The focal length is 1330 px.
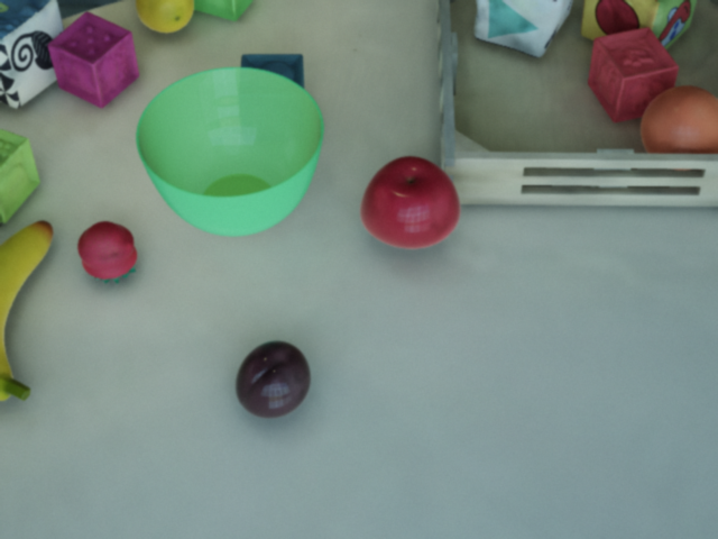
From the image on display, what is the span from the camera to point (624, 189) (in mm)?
1120

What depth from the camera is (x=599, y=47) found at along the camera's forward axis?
3.878ft

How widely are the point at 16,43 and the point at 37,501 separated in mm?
430

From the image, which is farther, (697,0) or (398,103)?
(697,0)

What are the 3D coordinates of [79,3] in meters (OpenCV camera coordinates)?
(-0.490, -0.465, 2.324)

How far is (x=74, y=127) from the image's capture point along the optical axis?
47.17 inches

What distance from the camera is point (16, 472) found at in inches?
37.82

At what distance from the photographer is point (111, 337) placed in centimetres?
104.1

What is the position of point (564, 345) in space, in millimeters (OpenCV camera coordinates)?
(160, 59, 1031)

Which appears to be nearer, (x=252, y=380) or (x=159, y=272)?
(x=252, y=380)

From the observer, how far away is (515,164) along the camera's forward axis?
1091 millimetres

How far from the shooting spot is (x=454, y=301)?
1.060 m

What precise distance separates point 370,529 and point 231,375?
0.170 m

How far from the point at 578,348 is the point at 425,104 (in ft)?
0.987

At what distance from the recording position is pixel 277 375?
0.953 m

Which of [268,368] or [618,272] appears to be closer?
[268,368]

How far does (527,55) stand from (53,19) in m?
0.438
